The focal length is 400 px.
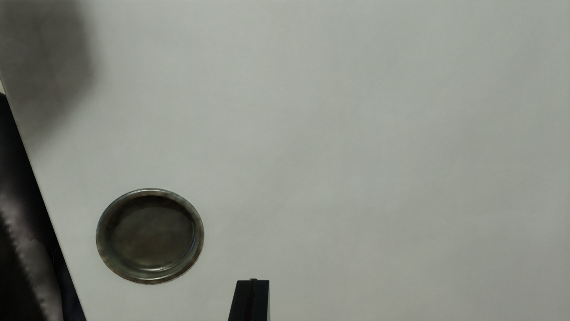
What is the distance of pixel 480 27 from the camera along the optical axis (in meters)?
0.251

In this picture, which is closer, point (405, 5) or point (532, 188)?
point (405, 5)

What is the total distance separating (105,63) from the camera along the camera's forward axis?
209 mm

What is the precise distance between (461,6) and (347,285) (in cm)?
19.8

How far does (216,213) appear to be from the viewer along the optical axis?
24.5cm

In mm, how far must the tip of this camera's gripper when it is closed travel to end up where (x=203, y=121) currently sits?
119

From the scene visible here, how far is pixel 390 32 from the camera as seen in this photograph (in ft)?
0.783

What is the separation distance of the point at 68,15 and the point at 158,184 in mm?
99

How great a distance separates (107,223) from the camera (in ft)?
0.775

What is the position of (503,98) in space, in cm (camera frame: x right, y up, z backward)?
(14.9, 4.2, -26.8)

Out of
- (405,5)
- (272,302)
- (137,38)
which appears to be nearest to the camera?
(137,38)

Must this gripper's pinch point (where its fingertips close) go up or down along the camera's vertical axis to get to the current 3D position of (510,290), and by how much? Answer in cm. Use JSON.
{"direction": "down", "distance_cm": 5.2}

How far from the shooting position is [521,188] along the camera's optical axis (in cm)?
29.2

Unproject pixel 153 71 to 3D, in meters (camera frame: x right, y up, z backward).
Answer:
(-0.072, 0.048, -0.215)

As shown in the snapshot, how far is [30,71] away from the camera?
20.2 centimetres

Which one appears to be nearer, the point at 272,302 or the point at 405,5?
the point at 405,5

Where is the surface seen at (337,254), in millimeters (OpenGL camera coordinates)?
(36, -65, -272)

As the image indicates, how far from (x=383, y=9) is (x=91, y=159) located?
0.189 meters

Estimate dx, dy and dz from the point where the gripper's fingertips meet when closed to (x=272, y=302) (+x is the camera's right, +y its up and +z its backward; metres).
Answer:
(0.003, -0.046, -0.129)

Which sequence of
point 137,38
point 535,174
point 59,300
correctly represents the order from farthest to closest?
point 59,300 > point 535,174 > point 137,38

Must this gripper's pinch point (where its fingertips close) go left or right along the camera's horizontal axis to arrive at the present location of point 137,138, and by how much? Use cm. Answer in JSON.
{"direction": "left", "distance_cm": 7.2}

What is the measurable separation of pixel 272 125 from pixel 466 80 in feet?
0.431

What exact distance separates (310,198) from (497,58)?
0.501ft

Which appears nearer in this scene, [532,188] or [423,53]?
[423,53]

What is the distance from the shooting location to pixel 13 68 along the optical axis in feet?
0.656

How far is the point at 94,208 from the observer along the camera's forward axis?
0.227 meters

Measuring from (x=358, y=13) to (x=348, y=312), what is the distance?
0.204 meters
